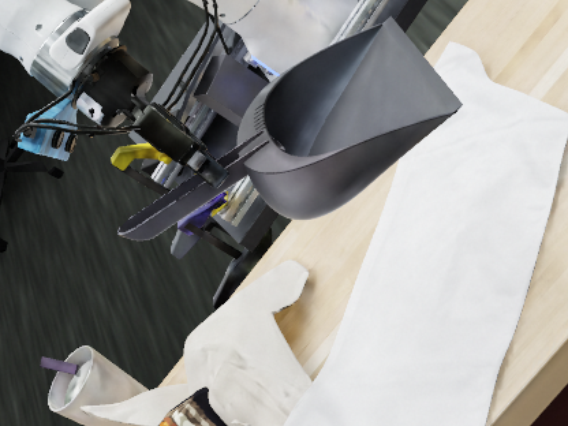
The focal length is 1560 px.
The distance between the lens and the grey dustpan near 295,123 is 1.68 meters.
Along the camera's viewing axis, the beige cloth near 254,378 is 1.85 meters out.
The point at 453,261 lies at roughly 1.75 meters from the camera.
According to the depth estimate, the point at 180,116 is 2.29 meters from the camera.
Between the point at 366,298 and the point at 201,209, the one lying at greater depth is the point at 201,209.
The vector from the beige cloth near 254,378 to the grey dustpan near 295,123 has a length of 0.34 meters.
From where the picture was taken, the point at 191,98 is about 2.32 meters away.
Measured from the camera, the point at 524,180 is 1.72 meters away.
